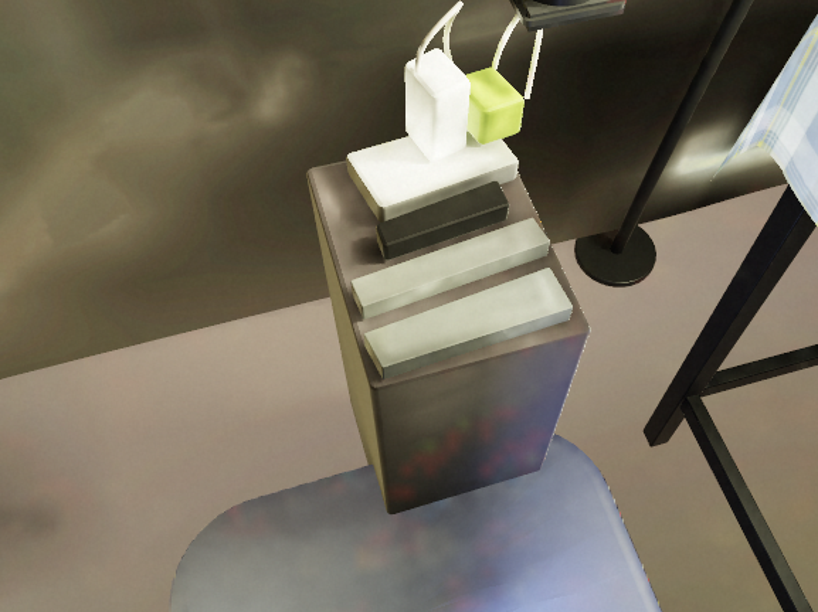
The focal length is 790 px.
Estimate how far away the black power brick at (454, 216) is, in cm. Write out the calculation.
Actual span ≈ 11.7 cm
Edge pixels: (378, 245), (505, 198)
Span in pixels = √((505 - 378)² + (245 - 198)²) = 135 px
Distance from the camera = focal length · actual span / span in pixels = 790 · 11.7 / 135 = 68.5 cm
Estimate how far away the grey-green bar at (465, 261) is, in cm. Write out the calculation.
Actual span ≈ 16.6 cm
Edge pixels: (355, 300), (544, 234)
Span in pixels = √((544 - 355)² + (300 - 234)²) = 200 px
Distance from the camera = focal length · actual span / span in pixels = 790 · 16.6 / 200 = 65.6 cm
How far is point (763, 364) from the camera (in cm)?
102.8
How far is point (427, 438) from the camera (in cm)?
72.3
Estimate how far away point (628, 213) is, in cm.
126.1
